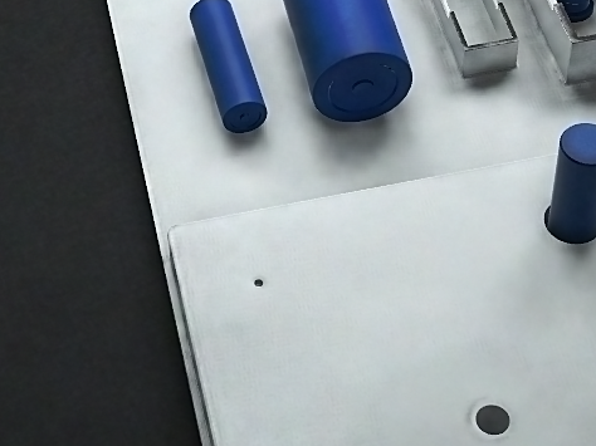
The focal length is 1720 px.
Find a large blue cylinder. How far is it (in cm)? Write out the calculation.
Position in the image: (356, 50)
Edges: (295, 41), (390, 10)
Apparent size = sqrt((390 - 295)^2 + (41 - 10)^2) = 100 px
Actual size: about 3.2 cm
Distance from the camera = focal length * actual size / apparent size = 1720 * 3.2 / 100 = 55.0 cm
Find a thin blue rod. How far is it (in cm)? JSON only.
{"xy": [233, 60], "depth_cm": 56.3}
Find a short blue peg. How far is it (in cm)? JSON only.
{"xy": [580, 206], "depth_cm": 49.3}
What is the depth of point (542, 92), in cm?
56.3
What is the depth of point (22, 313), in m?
0.527
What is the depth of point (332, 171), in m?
0.548
